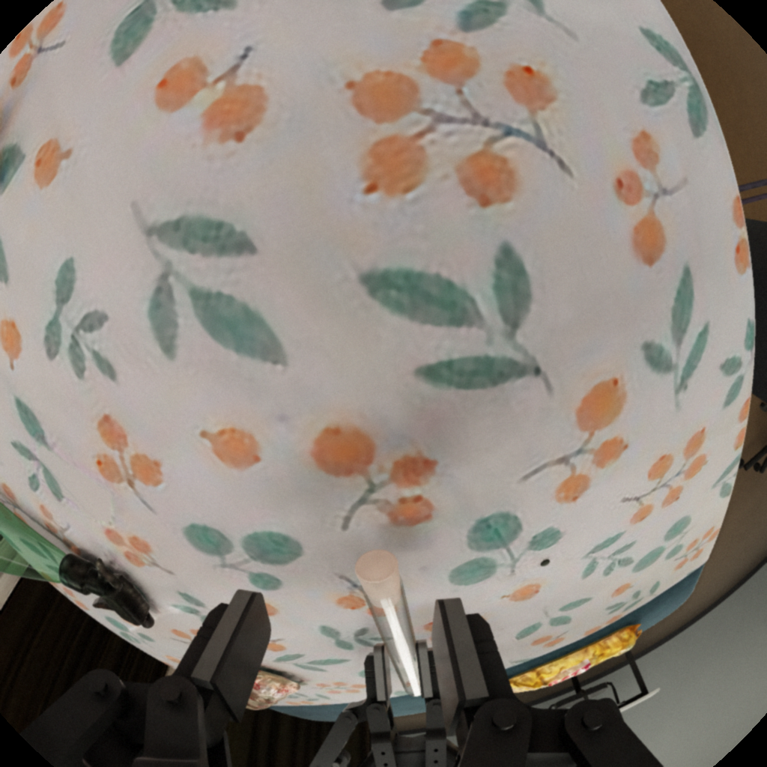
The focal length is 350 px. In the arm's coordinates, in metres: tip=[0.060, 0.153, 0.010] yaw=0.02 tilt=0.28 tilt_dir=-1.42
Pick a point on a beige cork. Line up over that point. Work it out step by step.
Beige cork: at (372, 579)
Going straight down, the gripper lands at: (353, 474)
Offset right in the picture ≈ 0.007 m
Offset up in the picture ≈ -0.030 m
Picture right, in the arm's axes = (cos(yaw), sin(yaw)) = (cos(0.02), sin(0.02)) = (1.000, 0.020)
Picture up, in the arm's axes = (-sin(yaw), cos(yaw)) = (-0.020, 1.000)
Move = offset right · picture right + offset up · picture up = 0.007 · (1.000, 0.020) + (-0.030) · (-0.020, 1.000) = (0.008, -0.030) m
Target = tip + move = (0.060, 0.153) + (0.008, -0.030) = (0.068, 0.123) m
Distance to move = √(0.008² + (-0.030)²) = 0.031 m
Lined up before moving (within 0.02 m)? 0.031 ≥ 0.02, so no
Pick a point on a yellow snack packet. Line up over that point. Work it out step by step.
Yellow snack packet: at (585, 656)
Going straight down, the gripper lands at: (353, 474)
Offset right in the picture ≈ 0.267 m
Offset up in the picture ≈ -0.331 m
Picture right, in the arm's axes = (cos(yaw), sin(yaw)) = (cos(0.02), sin(0.02)) = (1.000, 0.020)
Picture up, in the arm's axes = (-sin(yaw), cos(yaw)) = (-0.020, 1.000)
Move = offset right · picture right + offset up · picture up = 0.267 · (1.000, 0.020) + (-0.331) · (-0.020, 1.000) = (0.274, -0.326) m
Target = tip + move = (0.060, 0.153) + (0.274, -0.326) = (0.334, -0.173) m
Distance to move = √(0.274² + (-0.326)²) = 0.426 m
Lined up before moving (within 0.02 m)? 0.426 ≥ 0.02, so no
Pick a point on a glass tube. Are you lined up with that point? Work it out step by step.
Glass tube: at (397, 627)
Going straight down, the gripper lands at: (353, 474)
Offset right in the picture ≈ 0.019 m
Offset up in the picture ≈ -0.075 m
Picture right, in the arm's axes = (cos(yaw), sin(yaw)) = (cos(0.02), sin(0.02)) = (1.000, 0.020)
Picture up, in the arm's axes = (-sin(yaw), cos(yaw)) = (-0.020, 1.000)
Move = offset right · picture right + offset up · picture up = 0.019 · (1.000, 0.020) + (-0.075) · (-0.020, 1.000) = (0.021, -0.075) m
Target = tip + move = (0.060, 0.153) + (0.021, -0.075) = (0.081, 0.078) m
Distance to move = √(0.021² + (-0.075)²) = 0.078 m
Lined up (within 0.02 m)? 0.078 ≥ 0.02, so no
